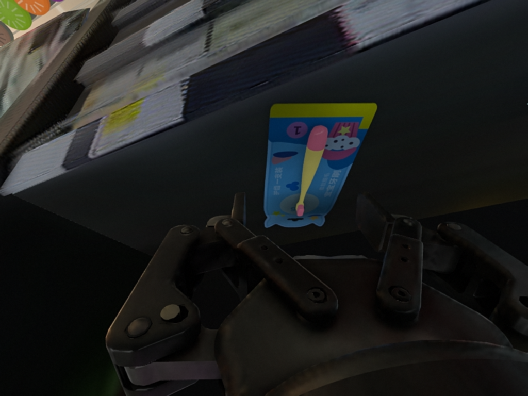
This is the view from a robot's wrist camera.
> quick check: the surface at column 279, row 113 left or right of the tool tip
Left.
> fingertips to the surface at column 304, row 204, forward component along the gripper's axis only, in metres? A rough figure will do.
0.12 m.
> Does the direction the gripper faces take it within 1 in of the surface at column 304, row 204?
No.
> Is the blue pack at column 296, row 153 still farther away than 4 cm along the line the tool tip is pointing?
Yes.
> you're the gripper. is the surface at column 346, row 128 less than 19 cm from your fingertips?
Yes.
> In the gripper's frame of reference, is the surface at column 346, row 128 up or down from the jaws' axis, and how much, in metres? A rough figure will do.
Up: 0.04 m.
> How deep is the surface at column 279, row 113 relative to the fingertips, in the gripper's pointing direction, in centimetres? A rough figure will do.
5 cm.
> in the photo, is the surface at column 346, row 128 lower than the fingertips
No.
